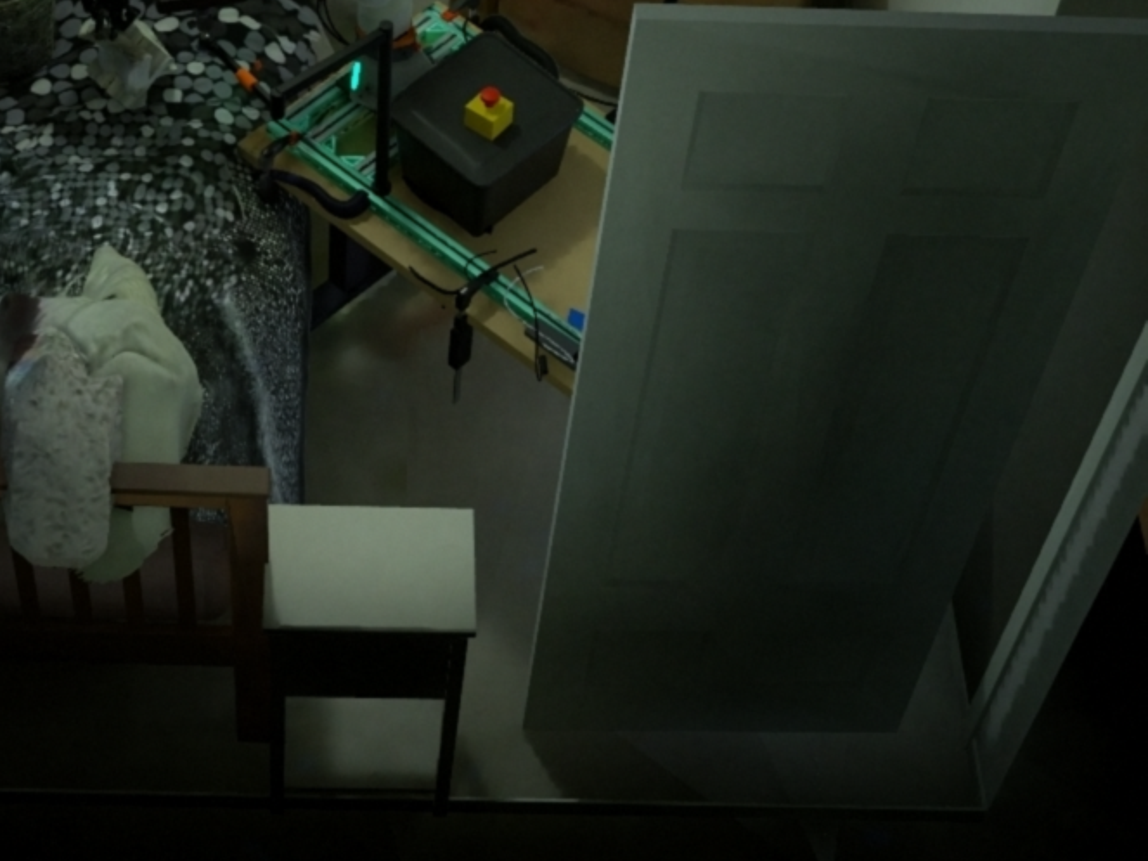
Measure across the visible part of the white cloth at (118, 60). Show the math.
True size ≈ 16.1 cm
Opposite edges: (96, 83), (150, 28)
Apparent size = √((150 - 96)² + (83 - 28)²) = 77 px
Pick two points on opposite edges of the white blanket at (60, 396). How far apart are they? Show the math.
True size ≈ 56.3 cm
Opposite edges: (8, 294), (143, 559)
Apparent size = √((143 - 8)² + (559 - 294)²) = 297 px
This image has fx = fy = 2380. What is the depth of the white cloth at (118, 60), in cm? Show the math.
Distance from the camera = focal length × true size / apparent size = 2380 × 16.1 / 77 = 497.6 cm
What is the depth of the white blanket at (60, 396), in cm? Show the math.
Distance from the camera = focal length × true size / apparent size = 2380 × 56.3 / 297 = 451.2 cm
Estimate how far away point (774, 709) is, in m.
5.03
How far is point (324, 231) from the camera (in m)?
5.89
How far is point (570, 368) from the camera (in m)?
4.61
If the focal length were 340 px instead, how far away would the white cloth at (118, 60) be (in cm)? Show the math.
Distance from the camera = focal length × true size / apparent size = 340 × 16.1 / 77 = 71.1 cm
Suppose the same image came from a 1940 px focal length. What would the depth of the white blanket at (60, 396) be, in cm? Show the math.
Distance from the camera = focal length × true size / apparent size = 1940 × 56.3 / 297 = 367.8 cm
